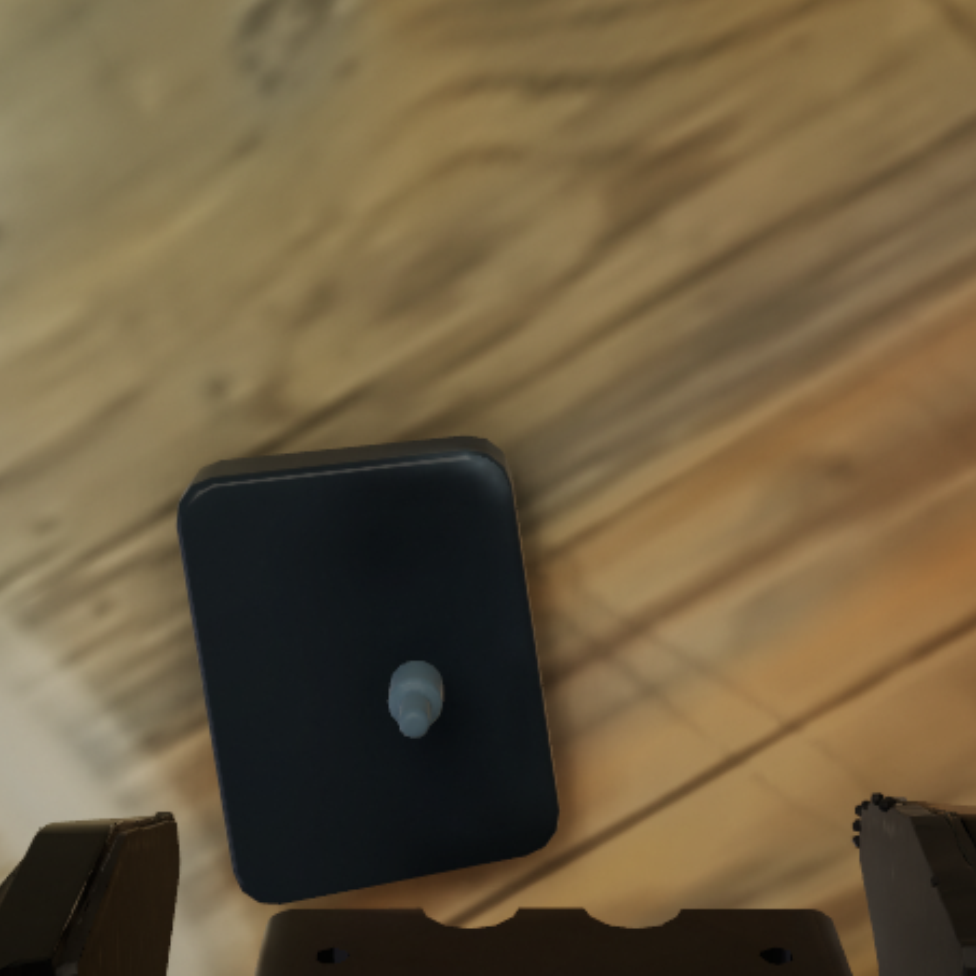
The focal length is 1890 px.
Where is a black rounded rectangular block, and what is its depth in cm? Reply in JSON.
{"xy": [333, 676], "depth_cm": 26.1}
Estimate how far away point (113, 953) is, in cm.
15.9
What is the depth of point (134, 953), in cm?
16.9
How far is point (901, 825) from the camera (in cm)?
17.2
